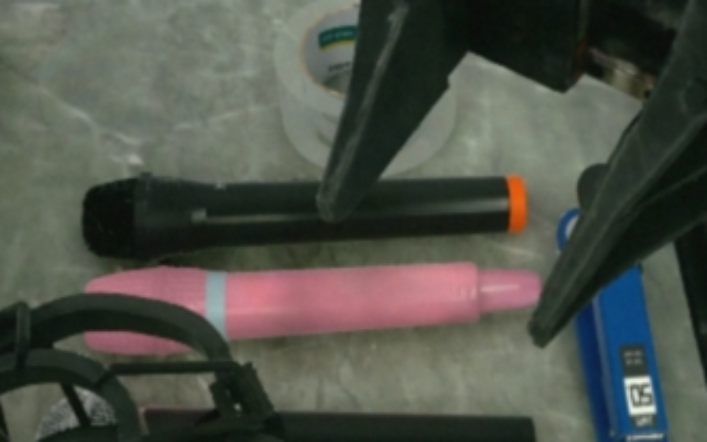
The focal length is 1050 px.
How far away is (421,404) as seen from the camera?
0.549 metres

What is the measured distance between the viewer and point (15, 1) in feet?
2.425

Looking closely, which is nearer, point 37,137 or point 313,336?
point 313,336

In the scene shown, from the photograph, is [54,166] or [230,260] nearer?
[230,260]

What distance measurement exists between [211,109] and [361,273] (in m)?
0.180

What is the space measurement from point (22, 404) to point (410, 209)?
22.2 centimetres

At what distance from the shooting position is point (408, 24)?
0.292 meters

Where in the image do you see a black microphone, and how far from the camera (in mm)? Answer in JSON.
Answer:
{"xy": [493, 207], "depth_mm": 581}

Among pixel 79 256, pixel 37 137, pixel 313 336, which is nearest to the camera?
pixel 313 336

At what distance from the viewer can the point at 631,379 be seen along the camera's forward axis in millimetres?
508

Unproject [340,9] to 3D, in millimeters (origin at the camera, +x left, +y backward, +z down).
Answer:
(8, -646, -131)

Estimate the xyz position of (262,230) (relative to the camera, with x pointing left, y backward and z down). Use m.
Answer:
(0.049, -0.580, 0.005)

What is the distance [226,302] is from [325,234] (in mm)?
70

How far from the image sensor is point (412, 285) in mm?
551

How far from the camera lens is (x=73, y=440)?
0.249m

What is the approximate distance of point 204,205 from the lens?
1.894 ft

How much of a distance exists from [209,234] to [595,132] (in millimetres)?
248

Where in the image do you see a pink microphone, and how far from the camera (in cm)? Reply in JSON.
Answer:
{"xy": [421, 304], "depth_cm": 55.0}

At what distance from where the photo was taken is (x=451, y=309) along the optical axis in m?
0.552
